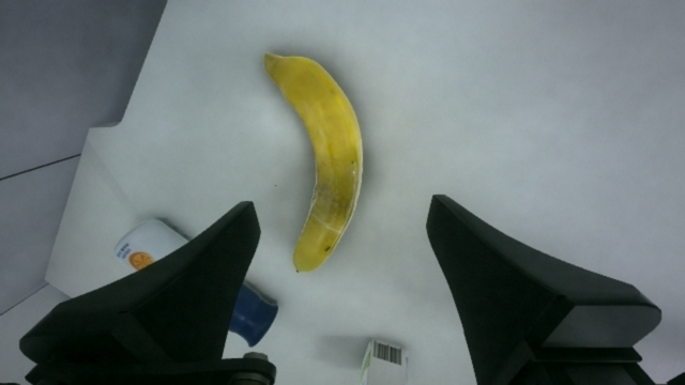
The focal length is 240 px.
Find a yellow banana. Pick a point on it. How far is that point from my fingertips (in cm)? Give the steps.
Where the fingertips would meet: pixel (342, 212), depth ≈ 12.1 cm
Yellow banana: pixel (333, 179), depth ≈ 15.9 cm
Ahead = object depth - fingertip depth = 15.9 - 12.1 = 3.8 cm
Right of the fingertips ≈ -0.6 cm
Down from the fingertips ≈ -1.9 cm
Straight-line distance = √(ahead² + right² + down²) = √(3.8² + (-0.6)² + (-1.9)²) = 4.3 cm
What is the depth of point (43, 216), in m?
0.278
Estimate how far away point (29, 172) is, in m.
0.213
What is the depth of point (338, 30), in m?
0.146
